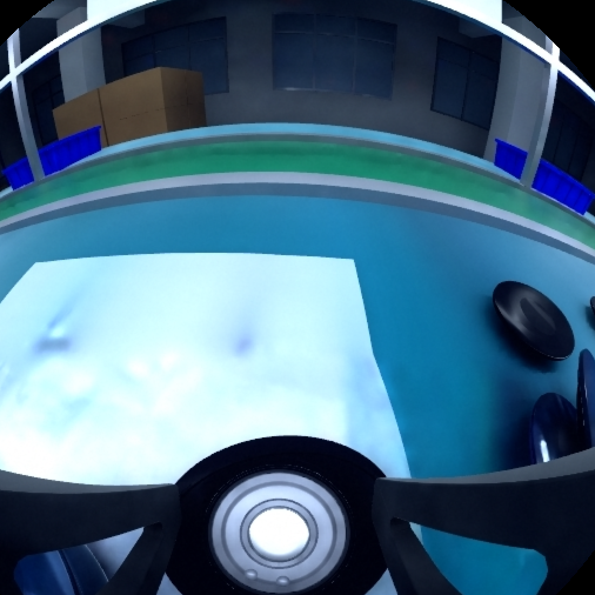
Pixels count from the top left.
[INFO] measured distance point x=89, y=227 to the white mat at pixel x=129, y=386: 22.6 centimetres
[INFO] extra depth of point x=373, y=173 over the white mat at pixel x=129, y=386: 27.1 centimetres
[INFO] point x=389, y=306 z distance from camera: 14.5 centimetres
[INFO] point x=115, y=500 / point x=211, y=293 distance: 11.9 centimetres
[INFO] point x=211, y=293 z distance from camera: 14.3 centimetres
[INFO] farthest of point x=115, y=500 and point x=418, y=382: Point x=418, y=382
